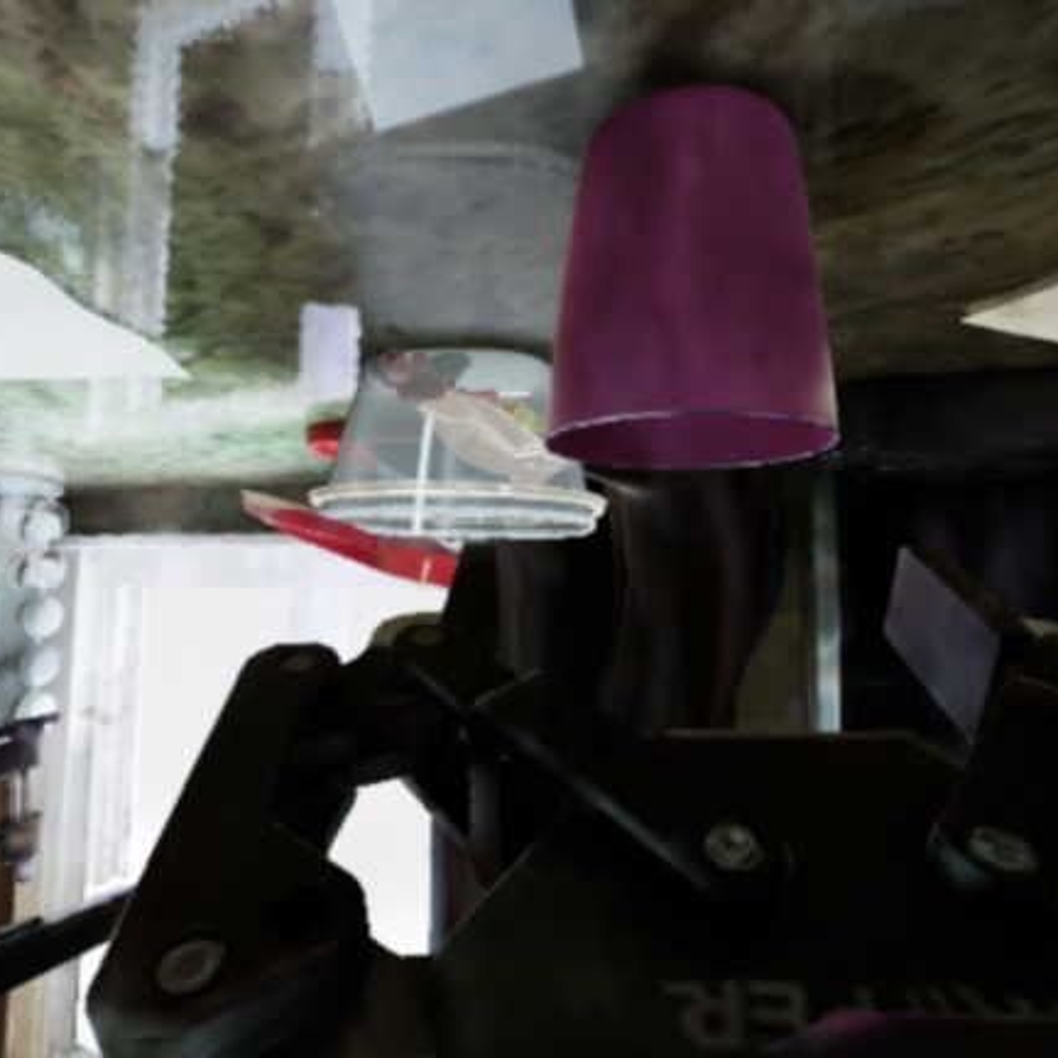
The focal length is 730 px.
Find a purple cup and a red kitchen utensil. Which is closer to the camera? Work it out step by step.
Purple cup: pixel (731, 292), depth ≈ 16.2 cm
Red kitchen utensil: pixel (412, 564), depth ≈ 32.6 cm
Compare the depths: 16.2 < 32.6
Closer: purple cup
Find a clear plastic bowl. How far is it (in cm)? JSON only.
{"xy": [446, 439], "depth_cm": 35.2}
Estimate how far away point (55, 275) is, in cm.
29.8
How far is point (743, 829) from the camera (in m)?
0.07
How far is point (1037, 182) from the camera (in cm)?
21.9
